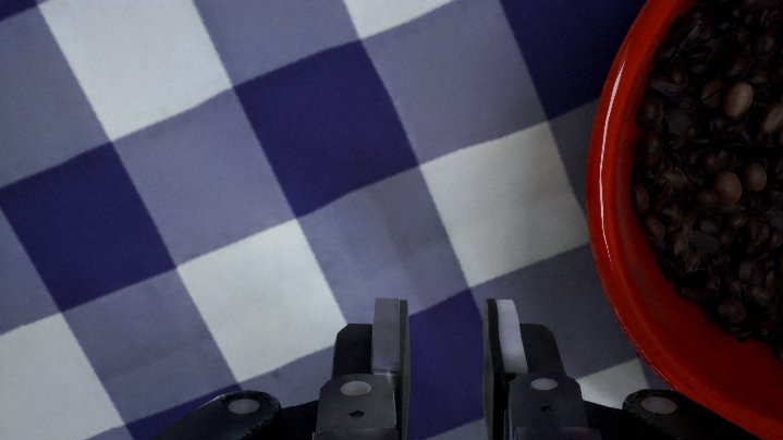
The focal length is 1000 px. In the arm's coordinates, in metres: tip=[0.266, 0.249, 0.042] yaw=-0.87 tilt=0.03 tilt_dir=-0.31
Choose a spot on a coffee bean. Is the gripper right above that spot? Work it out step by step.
Coffee bean: pixel (766, 119)
Going straight down, the gripper lands at: (427, 204)
Offset right in the picture: about 0.094 m
Offset up in the picture: about 0.031 m
Picture right, in the arm's axes = (cos(yaw), sin(yaw)) = (cos(-0.87), sin(-0.87)) = (0.645, -0.764)
Picture up, in the arm's axes = (-sin(yaw), cos(yaw)) = (0.764, 0.645)
Move = offset right * picture right + offset up * picture up = 0.094 * (0.645, -0.764) + 0.031 * (0.764, 0.645) = (0.084, -0.052) m
Target = tip + move = (0.266, 0.249) + (0.084, -0.052) = (0.350, 0.197) m
Length of the move = sqrt(0.084^2 + (-0.052)^2) = 0.099 m
Lined up (within 0.02 m)? 0.099 >= 0.02, so no
